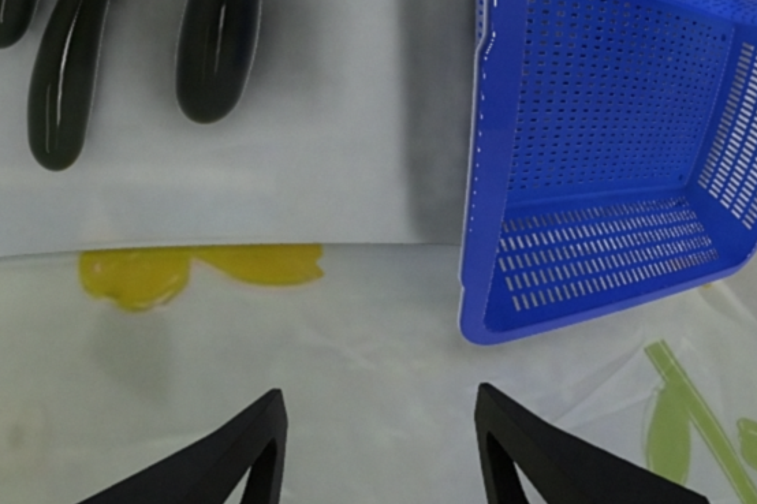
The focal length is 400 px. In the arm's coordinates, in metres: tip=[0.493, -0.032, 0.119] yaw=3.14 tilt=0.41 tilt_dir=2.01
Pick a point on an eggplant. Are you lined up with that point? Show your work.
Eggplant: pixel (48, 141)
Spot straight below the gripper: (317, 126)
Gap right in the image ≈ -0.161 m
Gap up in the image ≈ 0.051 m (as if seen from straight overhead; perspective puts the point's pixel below the landing spot)
Image right, in the arm's axes = (cos(yaw), sin(yaw)) = (cos(3.14), sin(3.14)) = (-1.000, 0.002)
Image up, in the arm's axes = (-sin(yaw), cos(yaw)) = (-0.002, -1.000)
Move = gap right × image right + gap up × image up = -0.161 × (-1.000, 0.002) + 0.051 × (-0.002, -1.000) = (0.161, -0.051) m
Target = tip + move = (0.493, -0.032) + (0.161, -0.051) = (0.654, -0.083) m
Distance to move = √(0.161² + (-0.051)²) = 0.169 m
Lined up (within 0.02 m)? 0.169 ≥ 0.02, so no
